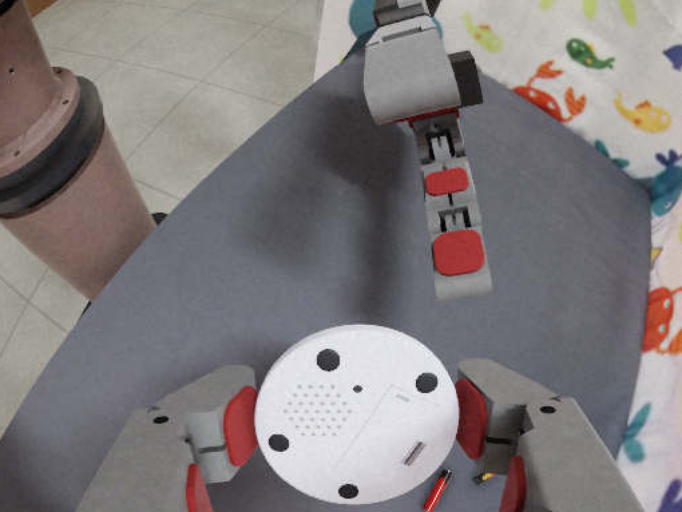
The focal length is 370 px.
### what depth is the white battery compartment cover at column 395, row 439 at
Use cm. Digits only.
14.2

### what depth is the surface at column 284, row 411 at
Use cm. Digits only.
14.2

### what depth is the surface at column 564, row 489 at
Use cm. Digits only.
6.6

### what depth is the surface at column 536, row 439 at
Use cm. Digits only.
9.1

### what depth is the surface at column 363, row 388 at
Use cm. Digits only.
14.0

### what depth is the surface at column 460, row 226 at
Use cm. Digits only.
24.0

